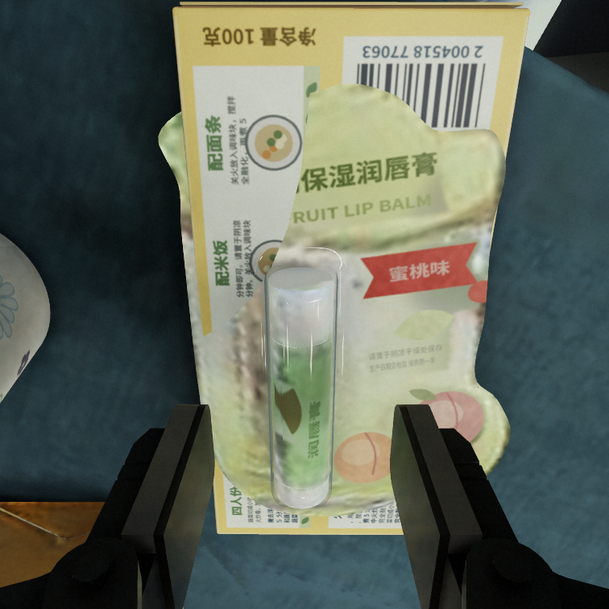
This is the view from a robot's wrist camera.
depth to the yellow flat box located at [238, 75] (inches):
4.3
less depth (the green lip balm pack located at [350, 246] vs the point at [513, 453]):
green lip balm pack located at [350, 246]
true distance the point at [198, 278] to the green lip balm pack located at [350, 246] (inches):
1.6
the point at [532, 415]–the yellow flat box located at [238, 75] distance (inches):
5.6
